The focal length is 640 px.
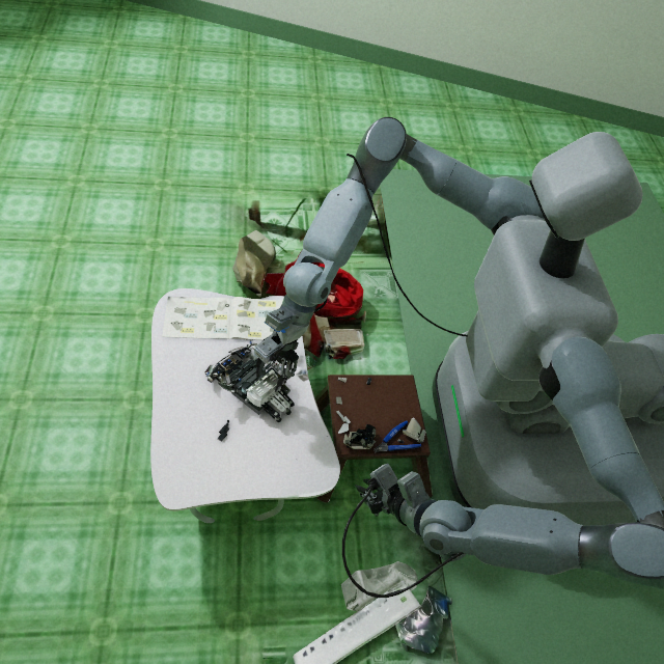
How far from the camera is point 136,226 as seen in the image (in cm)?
228.7

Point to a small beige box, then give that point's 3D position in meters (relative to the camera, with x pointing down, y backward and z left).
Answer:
(349, 336), at (0.015, -2.059, -0.055)

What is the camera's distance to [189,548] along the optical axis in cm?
164.4

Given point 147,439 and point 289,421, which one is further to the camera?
point 147,439

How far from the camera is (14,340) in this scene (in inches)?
76.69

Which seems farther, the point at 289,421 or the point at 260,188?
the point at 260,188

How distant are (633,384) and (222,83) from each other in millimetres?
2175

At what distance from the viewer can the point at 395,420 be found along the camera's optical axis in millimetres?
1751

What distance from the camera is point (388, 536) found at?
172.4 cm

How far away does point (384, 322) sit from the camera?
2162mm

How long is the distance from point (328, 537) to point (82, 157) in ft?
5.676

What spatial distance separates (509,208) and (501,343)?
0.304 metres

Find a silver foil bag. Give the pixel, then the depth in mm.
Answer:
[423, 619], 1587 mm

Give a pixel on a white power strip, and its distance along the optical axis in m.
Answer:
(350, 629), 1.549 m

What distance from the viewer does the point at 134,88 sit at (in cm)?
276.5

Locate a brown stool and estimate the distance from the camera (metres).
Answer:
[395, 402], 1.788 metres

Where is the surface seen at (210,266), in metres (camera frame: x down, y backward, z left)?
(-0.228, -2.218, 0.423)

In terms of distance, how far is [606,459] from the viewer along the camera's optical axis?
108.0 cm

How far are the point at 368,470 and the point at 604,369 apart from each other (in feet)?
2.803

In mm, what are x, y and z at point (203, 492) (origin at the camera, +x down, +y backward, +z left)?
(367, -1463, 293)

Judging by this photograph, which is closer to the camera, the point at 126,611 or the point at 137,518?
the point at 126,611
